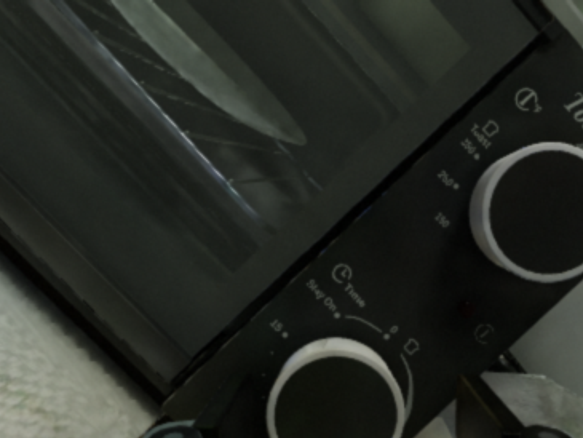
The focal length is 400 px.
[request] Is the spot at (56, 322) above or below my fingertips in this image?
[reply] The spot at (56, 322) appears above the fingertips in the image.
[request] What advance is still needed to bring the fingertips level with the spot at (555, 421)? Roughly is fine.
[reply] Still 3 centimetres.
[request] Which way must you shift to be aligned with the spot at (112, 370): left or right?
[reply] Easy: left.
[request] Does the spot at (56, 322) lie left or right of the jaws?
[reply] Going by the photo, left.
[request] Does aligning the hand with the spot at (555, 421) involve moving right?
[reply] Yes.
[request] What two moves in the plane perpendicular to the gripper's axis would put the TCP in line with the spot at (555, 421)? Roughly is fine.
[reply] Move the gripper 8 centimetres to the right and 2 centimetres down.
